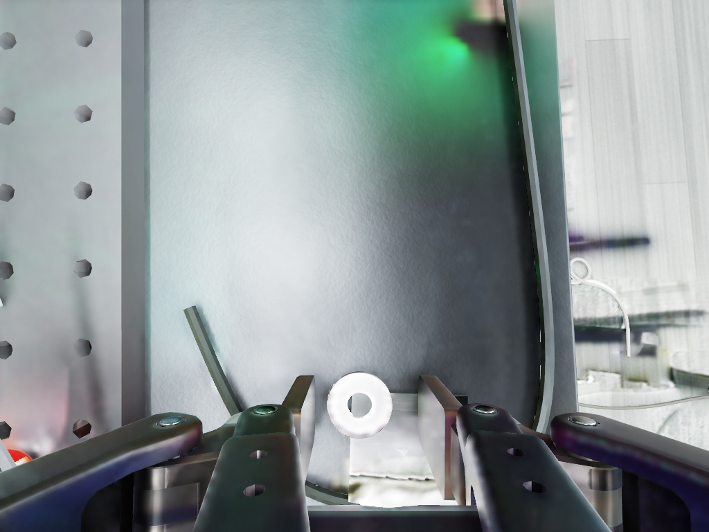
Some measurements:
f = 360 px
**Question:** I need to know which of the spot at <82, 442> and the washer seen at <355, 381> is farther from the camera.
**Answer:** washer seen at <355, 381>

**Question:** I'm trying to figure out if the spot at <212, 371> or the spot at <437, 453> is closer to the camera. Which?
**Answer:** spot at <437, 453>

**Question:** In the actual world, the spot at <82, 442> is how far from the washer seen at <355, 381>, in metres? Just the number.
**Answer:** 0.077

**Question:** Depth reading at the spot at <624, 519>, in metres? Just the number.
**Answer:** 0.071

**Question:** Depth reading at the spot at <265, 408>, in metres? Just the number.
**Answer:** 0.079

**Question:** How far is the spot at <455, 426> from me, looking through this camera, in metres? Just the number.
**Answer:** 0.084

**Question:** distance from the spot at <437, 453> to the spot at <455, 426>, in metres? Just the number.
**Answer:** 0.015

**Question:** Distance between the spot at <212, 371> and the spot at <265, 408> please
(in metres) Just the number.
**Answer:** 0.051

